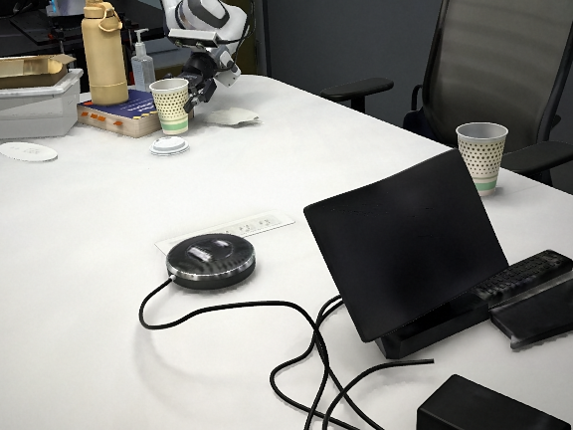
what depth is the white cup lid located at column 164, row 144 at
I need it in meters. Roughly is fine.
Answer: 1.7
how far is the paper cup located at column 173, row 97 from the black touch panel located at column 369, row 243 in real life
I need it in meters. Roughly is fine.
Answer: 0.9
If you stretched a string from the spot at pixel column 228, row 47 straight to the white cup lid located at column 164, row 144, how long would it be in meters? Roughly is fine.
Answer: 0.3
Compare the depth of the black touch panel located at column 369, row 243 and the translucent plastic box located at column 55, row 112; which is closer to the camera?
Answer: black touch panel
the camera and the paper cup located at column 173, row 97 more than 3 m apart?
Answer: no
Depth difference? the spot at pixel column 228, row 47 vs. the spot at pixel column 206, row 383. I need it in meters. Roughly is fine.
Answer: 0.9
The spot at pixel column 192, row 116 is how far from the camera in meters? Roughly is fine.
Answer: 1.9
